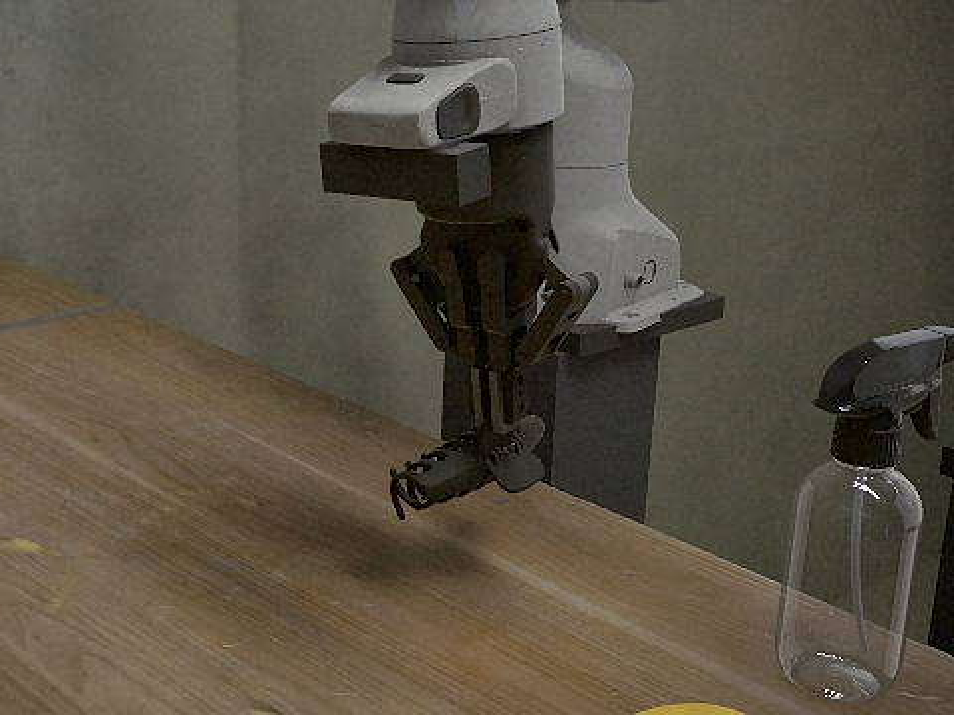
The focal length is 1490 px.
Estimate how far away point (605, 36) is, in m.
2.035
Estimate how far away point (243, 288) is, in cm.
176.4
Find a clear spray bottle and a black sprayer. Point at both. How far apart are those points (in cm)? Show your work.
Clear spray bottle: at (845, 511), depth ≈ 70.8 cm
Black sprayer: at (859, 386), depth ≈ 69.5 cm
Difference in the image plane ≈ 6.0 cm
Depth difference = 70.8 − 69.5 = 1.3 cm
Total distance = √(difference in the image plane² + depth difference²) = √(6.0² + 1.3²) = 6.1 cm
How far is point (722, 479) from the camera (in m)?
2.443
